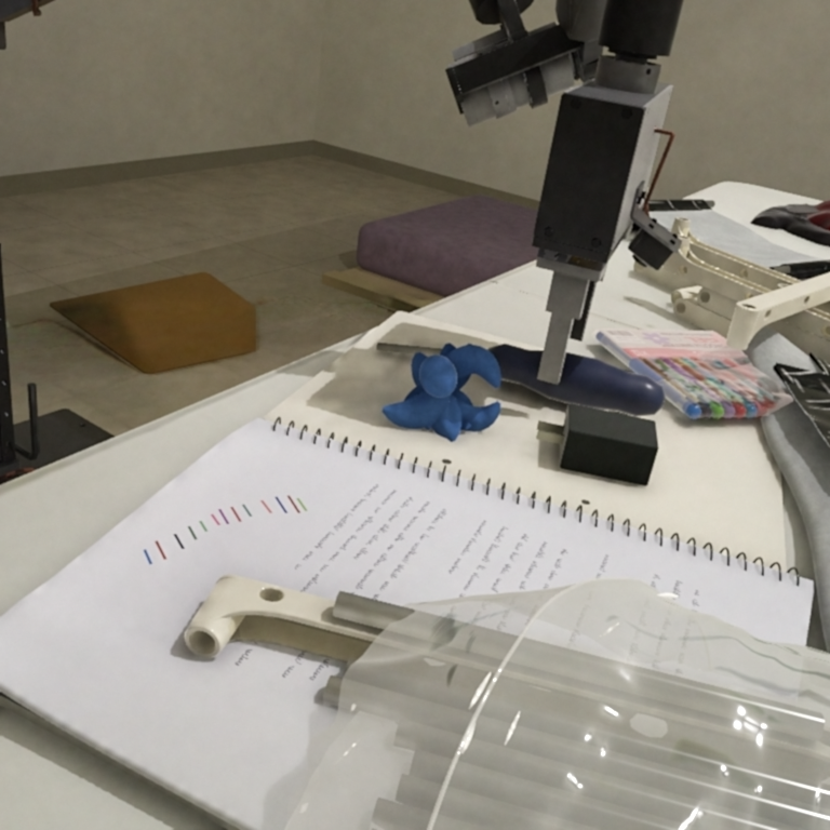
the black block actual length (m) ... 0.070
